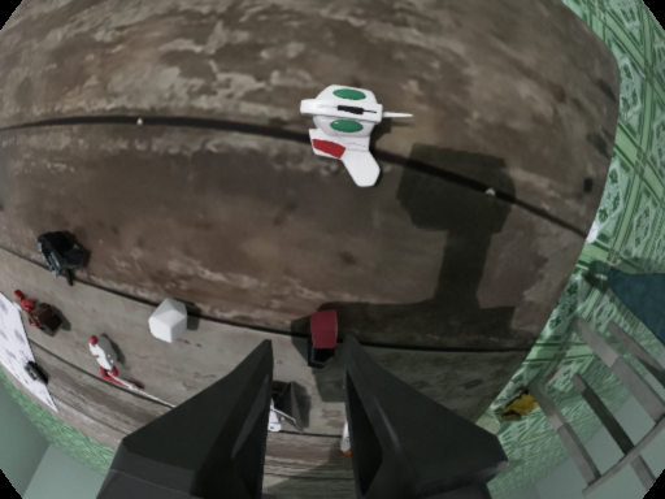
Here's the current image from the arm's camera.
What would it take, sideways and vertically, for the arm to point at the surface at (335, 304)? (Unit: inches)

right by 0.5 / up by 0.4

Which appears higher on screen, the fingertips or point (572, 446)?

the fingertips

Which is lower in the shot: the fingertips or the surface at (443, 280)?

the fingertips

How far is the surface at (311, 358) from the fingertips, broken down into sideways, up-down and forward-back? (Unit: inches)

right by 0.0 / down by 0.4 / forward by 0.2

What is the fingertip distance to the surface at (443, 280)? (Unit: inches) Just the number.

2.7

